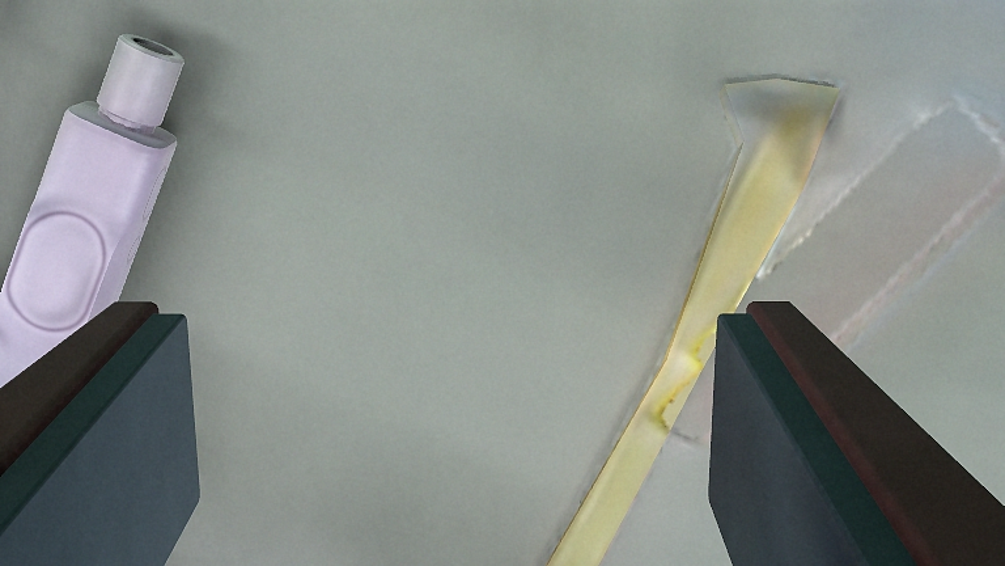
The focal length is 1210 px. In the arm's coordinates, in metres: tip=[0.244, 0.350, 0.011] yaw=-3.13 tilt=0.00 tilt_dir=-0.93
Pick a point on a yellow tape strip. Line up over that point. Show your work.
Yellow tape strip: pixel (781, 147)
Going straight down, the gripper lands at: (470, 248)
Offset right in the image ≈ 0.044 m
Offset up in the image ≈ 0.015 m
Image right, in the arm's axes = (cos(yaw), sin(yaw)) = (cos(-3.13), sin(-3.13)) = (-1.000, -0.012)
Image up, in the arm's axes = (-sin(yaw), cos(yaw)) = (0.012, -1.000)
Move = offset right * image right + offset up * image up = 0.044 * (-1.000, -0.012) + 0.015 * (0.012, -1.000) = (-0.044, -0.016) m
Target = tip + move = (0.244, 0.350) + (-0.044, -0.016) = (0.200, 0.334) m
Distance to move = sqrt((-0.044)^2 + (-0.016)^2) = 0.047 m
Already lined up (within 0.02 m)? 0.047 >= 0.02, so no
